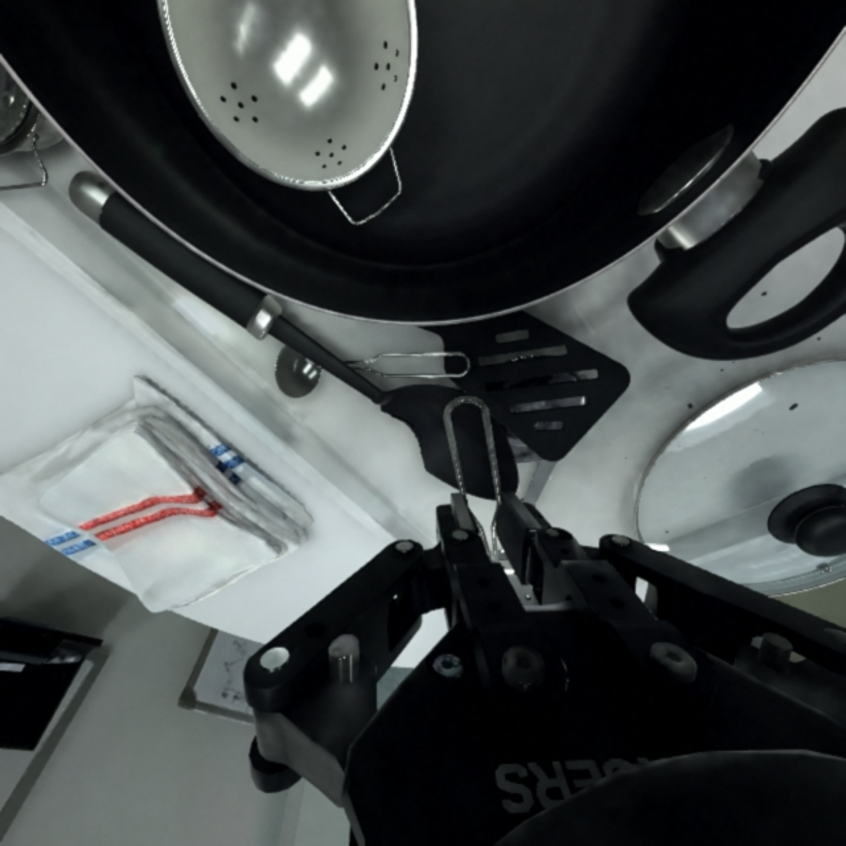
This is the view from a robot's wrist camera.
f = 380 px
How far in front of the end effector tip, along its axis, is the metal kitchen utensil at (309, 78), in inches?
About 2.3 inches, forward only.
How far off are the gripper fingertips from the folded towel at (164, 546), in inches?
Estimated at 11.4 inches.
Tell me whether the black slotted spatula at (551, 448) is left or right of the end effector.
Right, I think.
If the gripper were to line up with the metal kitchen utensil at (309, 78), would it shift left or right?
Hmm, left.
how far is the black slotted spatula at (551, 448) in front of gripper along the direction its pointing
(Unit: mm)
It's 93 millimetres.
